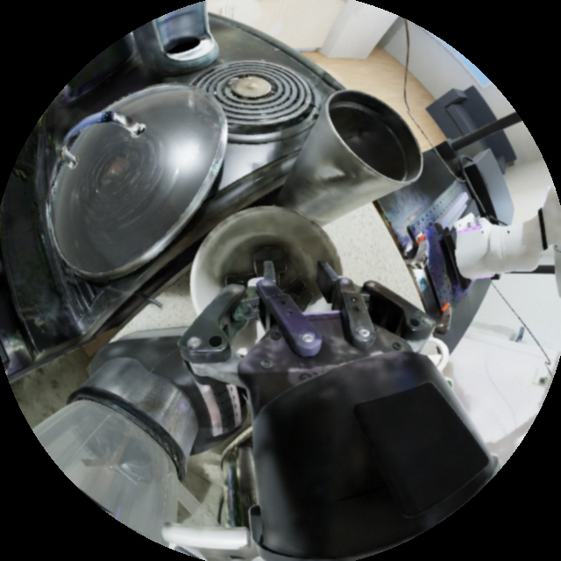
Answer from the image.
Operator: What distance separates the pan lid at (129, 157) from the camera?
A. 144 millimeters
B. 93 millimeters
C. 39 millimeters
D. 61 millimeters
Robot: A
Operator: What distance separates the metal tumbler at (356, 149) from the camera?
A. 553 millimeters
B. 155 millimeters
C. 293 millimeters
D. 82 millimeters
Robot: B
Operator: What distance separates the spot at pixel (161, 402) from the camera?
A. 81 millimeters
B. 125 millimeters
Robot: B
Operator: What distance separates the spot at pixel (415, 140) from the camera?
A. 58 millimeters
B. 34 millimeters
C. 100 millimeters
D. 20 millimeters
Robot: C
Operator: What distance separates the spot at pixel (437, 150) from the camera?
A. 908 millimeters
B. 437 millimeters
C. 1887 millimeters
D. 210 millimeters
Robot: B
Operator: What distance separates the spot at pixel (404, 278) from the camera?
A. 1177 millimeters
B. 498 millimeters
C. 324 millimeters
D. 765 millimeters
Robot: C
